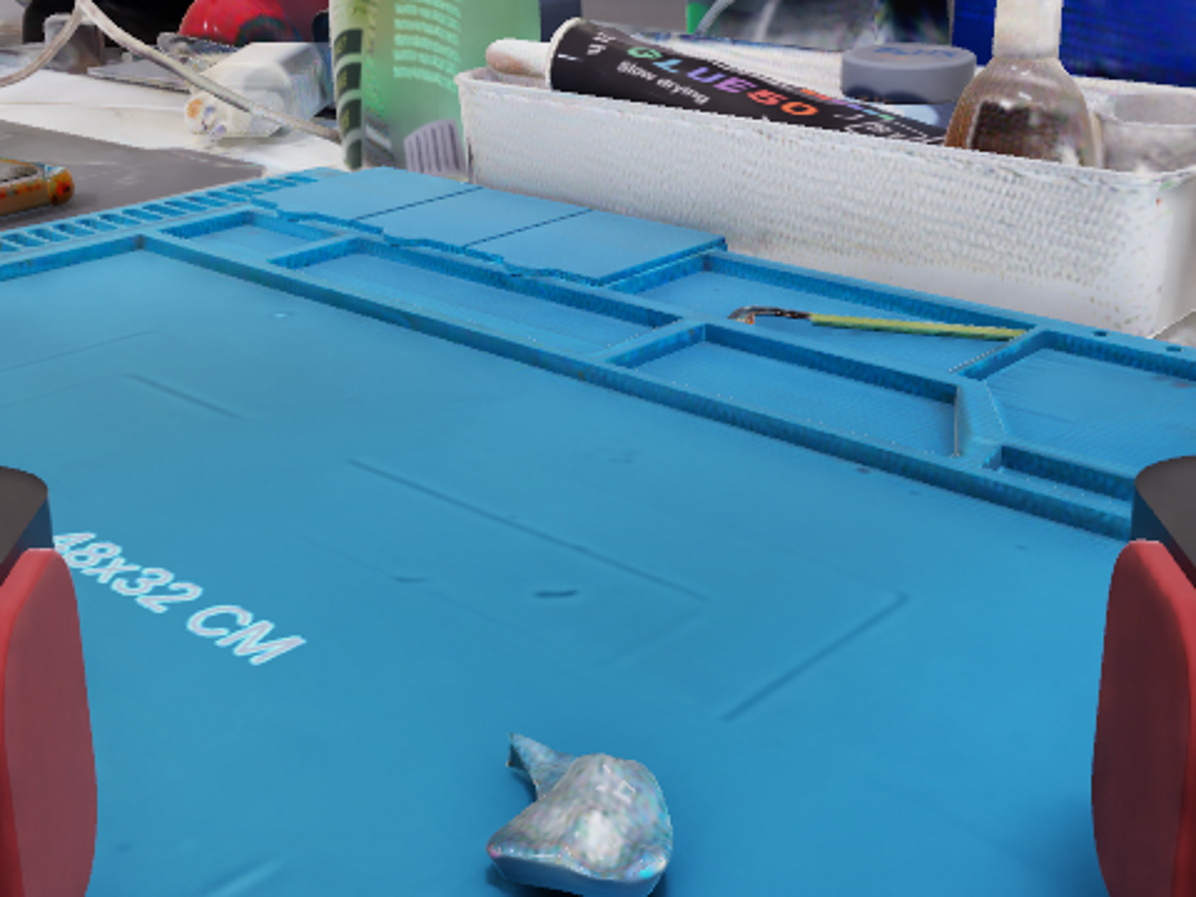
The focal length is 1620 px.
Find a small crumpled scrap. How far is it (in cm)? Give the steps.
Position in the image: (629, 840)
Endpoints: (524, 809), (672, 840)
Size in pixels = √((672 - 524)² + (840 - 809)²) = 151 px
True size ≈ 1.7 cm
Distance = focal length × true size / size in pixels = 1620 × 1.7 / 151 = 18.2 cm
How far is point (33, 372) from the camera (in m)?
0.339
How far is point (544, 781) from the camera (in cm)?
18.9
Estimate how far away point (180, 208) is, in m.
0.465
